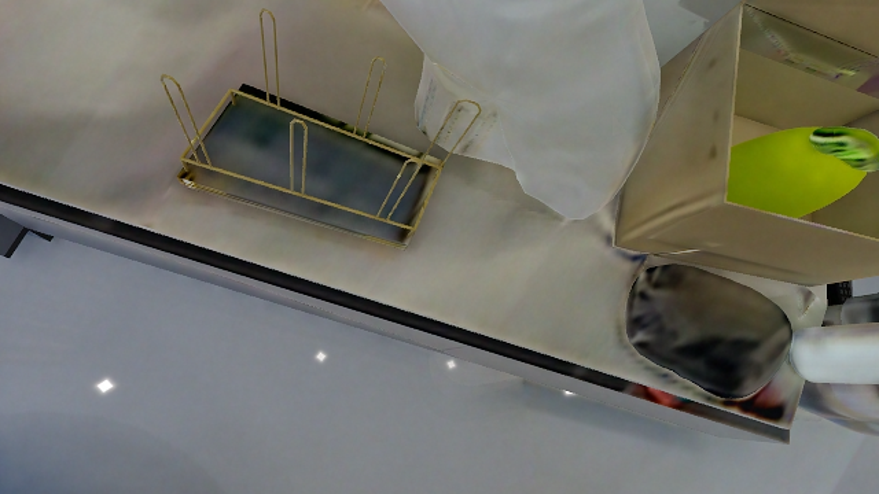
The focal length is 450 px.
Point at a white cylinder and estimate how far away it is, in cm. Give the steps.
Pixel: (813, 351)
Edge pixels: (833, 325), (833, 382)
Apparent size = 382 - 325 = 57 px
True size ≈ 7.2 cm
Distance = focal length · true size / apparent size = 450 · 7.2 / 57 = 56.8 cm
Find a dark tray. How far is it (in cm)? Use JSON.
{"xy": [326, 180], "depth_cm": 45.0}
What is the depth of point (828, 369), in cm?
56.1
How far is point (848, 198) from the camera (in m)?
0.64
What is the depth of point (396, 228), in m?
0.46
